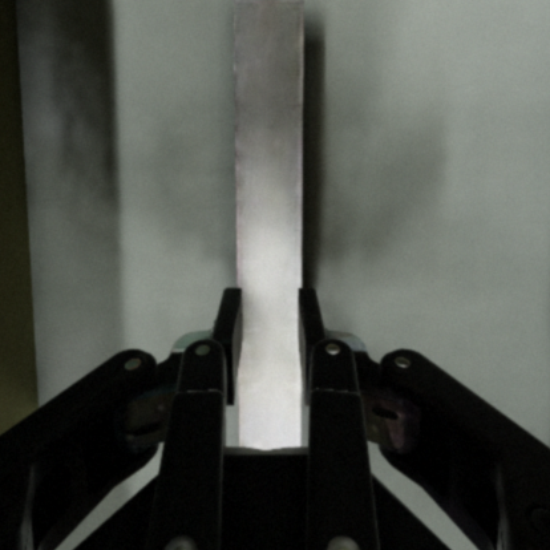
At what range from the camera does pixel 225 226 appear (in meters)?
0.181

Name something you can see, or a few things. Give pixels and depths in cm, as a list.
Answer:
- metal strip (278,278): 17.4 cm

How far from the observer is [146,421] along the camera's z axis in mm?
132

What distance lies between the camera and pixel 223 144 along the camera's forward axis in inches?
6.51

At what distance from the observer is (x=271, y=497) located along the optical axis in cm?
10.0

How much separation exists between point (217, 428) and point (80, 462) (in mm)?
37

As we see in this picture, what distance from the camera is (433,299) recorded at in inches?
7.60

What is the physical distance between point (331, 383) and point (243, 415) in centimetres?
8.6

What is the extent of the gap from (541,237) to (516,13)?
0.302 feet

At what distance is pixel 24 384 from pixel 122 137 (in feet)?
0.365

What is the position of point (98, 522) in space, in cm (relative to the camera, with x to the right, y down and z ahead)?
(-8.0, 9.8, 24.2)

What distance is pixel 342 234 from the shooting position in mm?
181

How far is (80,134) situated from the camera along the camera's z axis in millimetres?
164

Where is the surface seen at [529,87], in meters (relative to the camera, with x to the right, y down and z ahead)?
(0.102, -0.077, 0.153)

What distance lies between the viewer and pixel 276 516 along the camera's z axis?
9.7cm
